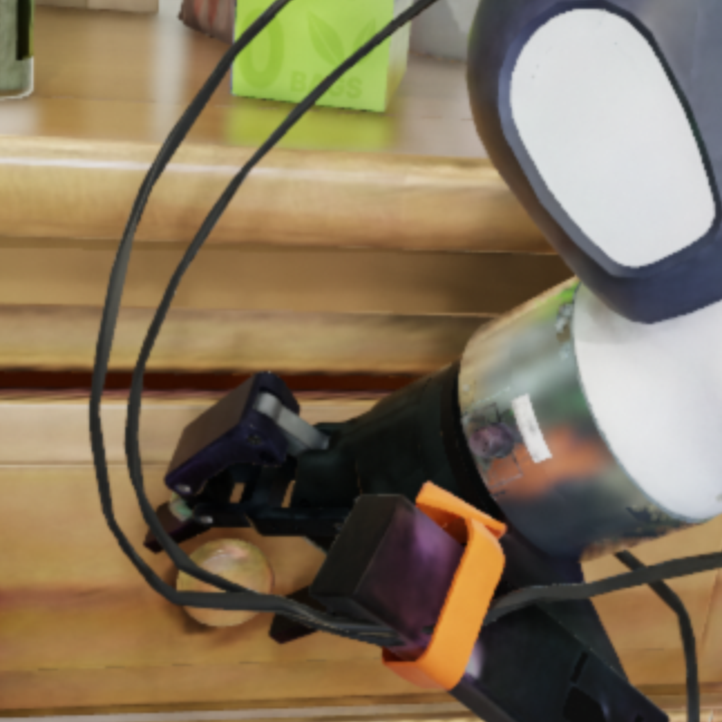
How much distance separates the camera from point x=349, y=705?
Its depth is about 65.1cm.

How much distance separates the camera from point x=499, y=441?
Its depth is about 42.1cm.

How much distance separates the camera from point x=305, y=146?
Its depth is about 52.7cm.

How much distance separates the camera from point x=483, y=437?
Its depth is about 42.0cm.

